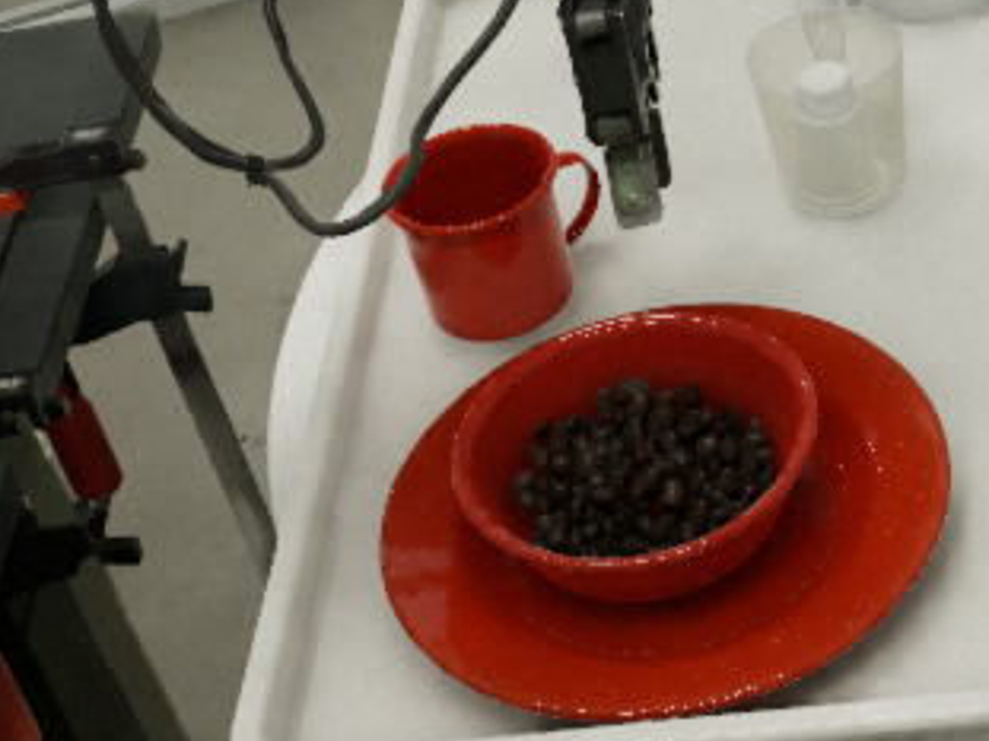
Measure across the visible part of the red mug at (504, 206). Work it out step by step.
Real size ≈ 11.1 cm
Opposite edges: (439, 328), (541, 137)
Size in pixels = √((541 − 439)² + (328 − 137)²) = 217 px
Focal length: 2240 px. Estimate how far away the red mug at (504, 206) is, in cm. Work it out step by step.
Depth = focal length × real size ÷ size in pixels = 2240 × 11.1 ÷ 217 = 114.6 cm
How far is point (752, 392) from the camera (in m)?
1.026
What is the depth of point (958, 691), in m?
0.905
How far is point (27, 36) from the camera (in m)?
1.352
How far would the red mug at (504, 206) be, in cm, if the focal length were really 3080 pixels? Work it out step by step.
Depth = focal length × real size ÷ size in pixels = 3080 × 11.1 ÷ 217 = 157.5 cm
